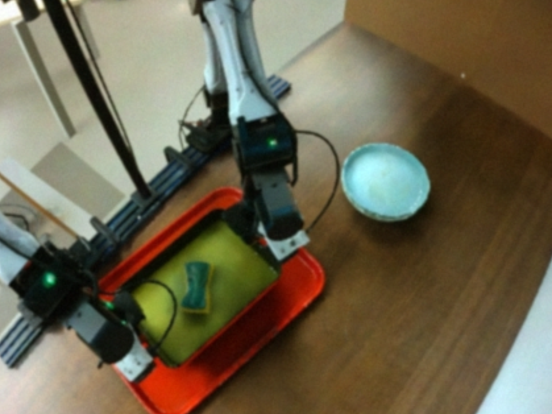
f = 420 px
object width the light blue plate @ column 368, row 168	7 in.
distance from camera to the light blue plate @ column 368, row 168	35 in.
